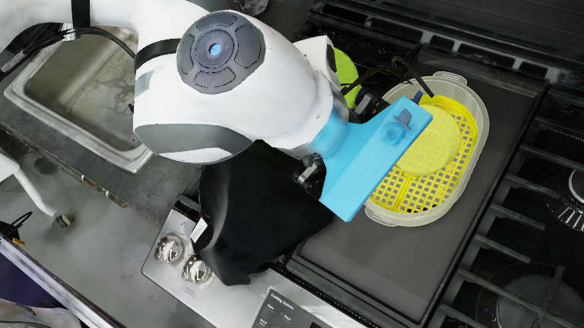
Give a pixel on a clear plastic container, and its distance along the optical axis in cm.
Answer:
(438, 81), 79.5 cm

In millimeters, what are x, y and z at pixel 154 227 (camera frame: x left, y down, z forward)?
(574, 265, 2024)

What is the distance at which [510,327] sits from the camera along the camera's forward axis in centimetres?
69.2

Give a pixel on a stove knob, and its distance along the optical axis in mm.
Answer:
[171,250], 869 mm

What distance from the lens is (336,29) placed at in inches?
39.83

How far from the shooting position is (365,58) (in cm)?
92.7

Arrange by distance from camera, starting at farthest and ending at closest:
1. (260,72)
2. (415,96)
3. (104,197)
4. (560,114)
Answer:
(104,197), (560,114), (415,96), (260,72)

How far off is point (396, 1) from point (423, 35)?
0.310 ft

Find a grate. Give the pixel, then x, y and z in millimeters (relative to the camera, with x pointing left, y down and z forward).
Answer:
(448, 298), at (-229, 198, 711)

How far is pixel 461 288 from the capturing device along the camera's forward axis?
2.510 ft

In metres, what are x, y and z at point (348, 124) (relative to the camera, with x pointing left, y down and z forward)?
(-0.058, -0.041, 0.494)

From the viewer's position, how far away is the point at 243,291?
818 millimetres

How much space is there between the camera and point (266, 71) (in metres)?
0.363

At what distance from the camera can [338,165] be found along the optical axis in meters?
0.485

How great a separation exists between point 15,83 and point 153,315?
0.981 metres

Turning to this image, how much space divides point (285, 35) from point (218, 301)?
0.643 metres

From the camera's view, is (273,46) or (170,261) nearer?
(273,46)

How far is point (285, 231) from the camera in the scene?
0.771 m

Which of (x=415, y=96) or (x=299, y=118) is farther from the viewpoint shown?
(x=415, y=96)

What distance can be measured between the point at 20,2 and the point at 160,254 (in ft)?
1.779
